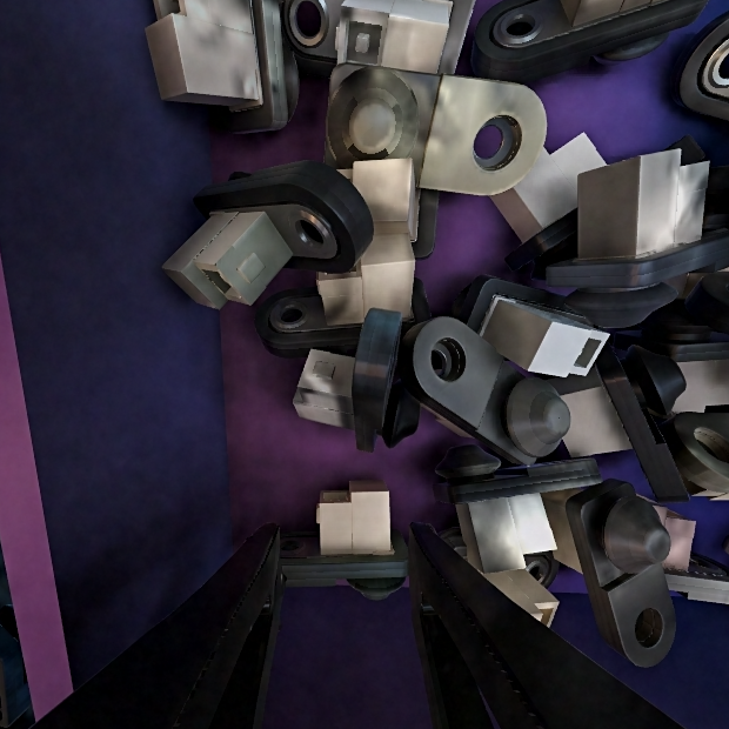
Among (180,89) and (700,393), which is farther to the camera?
(700,393)

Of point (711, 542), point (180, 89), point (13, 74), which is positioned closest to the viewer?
point (13, 74)

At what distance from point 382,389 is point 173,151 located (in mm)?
72

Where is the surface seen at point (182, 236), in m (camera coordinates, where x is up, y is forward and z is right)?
(0.031, 0.078, -0.045)

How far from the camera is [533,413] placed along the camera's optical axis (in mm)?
82

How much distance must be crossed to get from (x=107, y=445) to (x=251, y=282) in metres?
0.039

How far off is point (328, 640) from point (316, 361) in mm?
86

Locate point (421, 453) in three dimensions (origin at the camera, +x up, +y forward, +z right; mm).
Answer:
(-29, 115, 17)

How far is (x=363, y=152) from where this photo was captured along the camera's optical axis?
0.224 feet

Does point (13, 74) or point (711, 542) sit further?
point (711, 542)

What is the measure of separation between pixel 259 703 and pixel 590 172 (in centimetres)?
11.8

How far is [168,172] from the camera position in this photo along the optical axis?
0.072 meters

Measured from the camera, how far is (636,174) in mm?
67

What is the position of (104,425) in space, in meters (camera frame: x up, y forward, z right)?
(-0.011, 0.056, -0.047)

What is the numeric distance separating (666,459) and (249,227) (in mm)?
114

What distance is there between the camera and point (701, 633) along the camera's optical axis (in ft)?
0.405

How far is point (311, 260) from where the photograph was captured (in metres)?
0.071

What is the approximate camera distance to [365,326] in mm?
64

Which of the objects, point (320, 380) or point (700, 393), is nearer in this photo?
point (320, 380)

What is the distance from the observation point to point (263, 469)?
11.0 cm

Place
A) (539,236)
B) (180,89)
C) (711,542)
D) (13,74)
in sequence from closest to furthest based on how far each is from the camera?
(13,74)
(180,89)
(539,236)
(711,542)

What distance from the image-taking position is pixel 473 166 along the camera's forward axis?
77mm

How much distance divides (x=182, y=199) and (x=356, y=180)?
44mm
